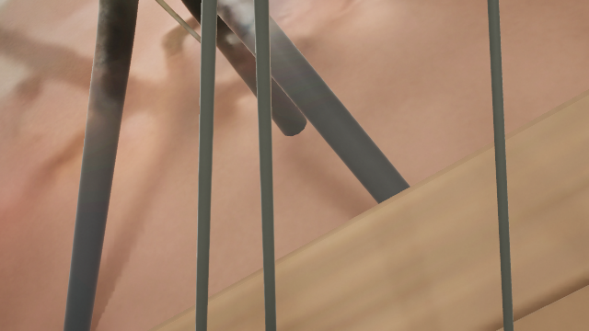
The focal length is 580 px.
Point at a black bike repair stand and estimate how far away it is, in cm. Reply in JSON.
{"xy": [108, 36], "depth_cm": 49.1}
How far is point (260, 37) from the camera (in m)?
0.074
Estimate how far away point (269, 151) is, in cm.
8.2
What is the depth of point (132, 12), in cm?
48.7
